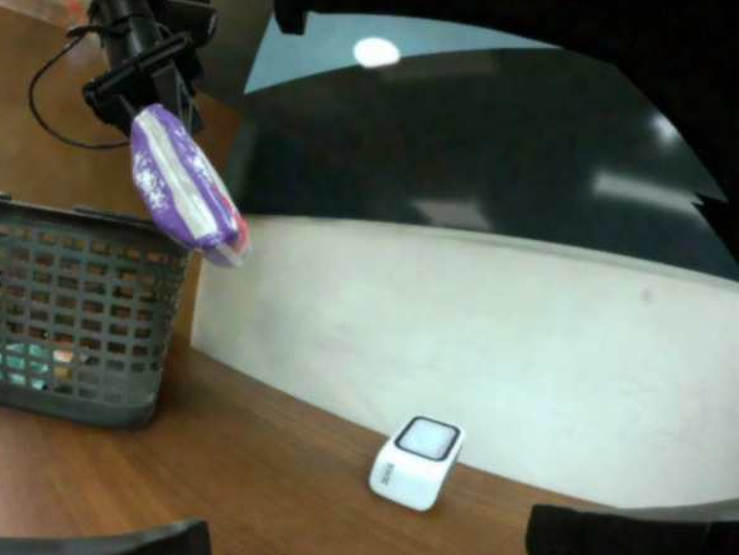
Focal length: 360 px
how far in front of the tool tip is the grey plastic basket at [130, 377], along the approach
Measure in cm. About 31.6 centimetres.
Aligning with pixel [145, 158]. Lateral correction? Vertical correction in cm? 14.8 centimetres left and 17.3 centimetres up, roughly.
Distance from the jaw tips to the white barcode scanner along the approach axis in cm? About 32.6 centimetres along the axis.
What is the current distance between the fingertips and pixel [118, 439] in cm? About 44.0 centimetres straight-line.
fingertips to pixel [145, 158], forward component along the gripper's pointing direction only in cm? Roughly 14.0 centimetres ahead of the tips.
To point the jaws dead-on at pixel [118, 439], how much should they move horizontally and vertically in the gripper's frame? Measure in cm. Shift 29.0 centimetres left and 10.0 centimetres down.
